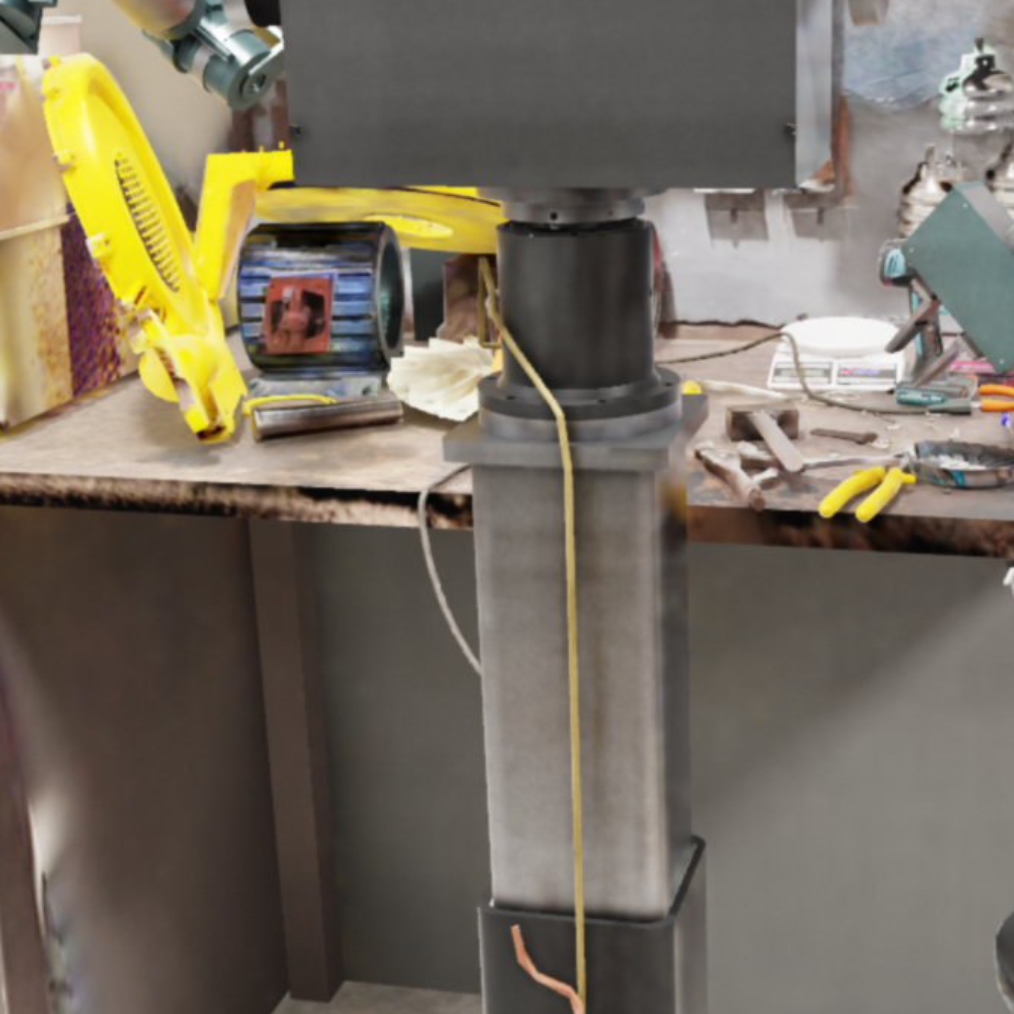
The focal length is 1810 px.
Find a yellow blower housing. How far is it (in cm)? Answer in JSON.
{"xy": [91, 129], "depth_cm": 170.9}
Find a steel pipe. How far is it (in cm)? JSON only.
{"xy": [365, 415], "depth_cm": 185.9}
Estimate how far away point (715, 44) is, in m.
1.04
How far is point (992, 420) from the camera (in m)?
1.86
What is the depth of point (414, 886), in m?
2.60
